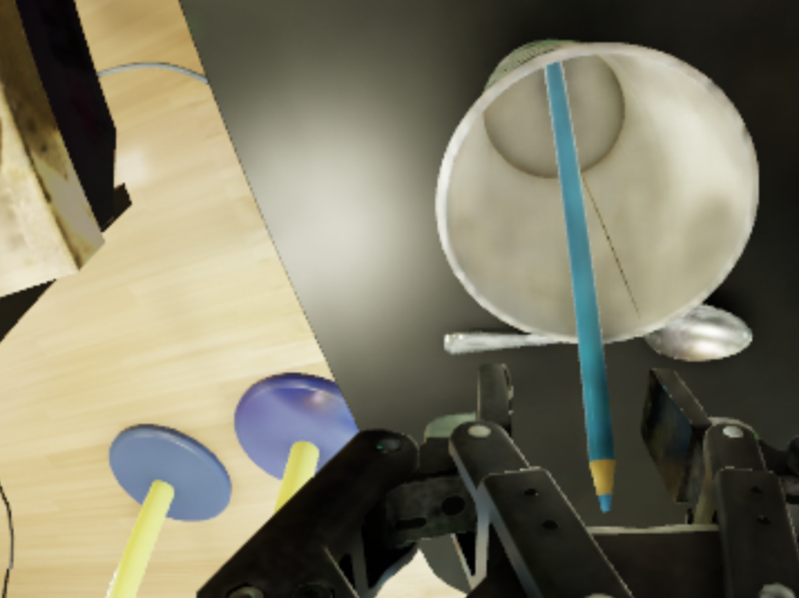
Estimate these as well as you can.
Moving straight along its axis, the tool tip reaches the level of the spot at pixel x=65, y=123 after 13 centimeters.
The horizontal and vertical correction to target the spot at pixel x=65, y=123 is 24 centimeters left and 9 centimeters up.
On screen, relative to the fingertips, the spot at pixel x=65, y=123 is higher.
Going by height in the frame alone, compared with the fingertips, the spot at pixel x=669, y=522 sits lower.
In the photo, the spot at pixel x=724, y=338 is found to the right of the gripper.
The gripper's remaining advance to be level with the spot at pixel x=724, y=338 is 13 centimeters.
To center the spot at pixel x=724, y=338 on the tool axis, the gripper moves 10 centimeters right and 3 centimeters down.
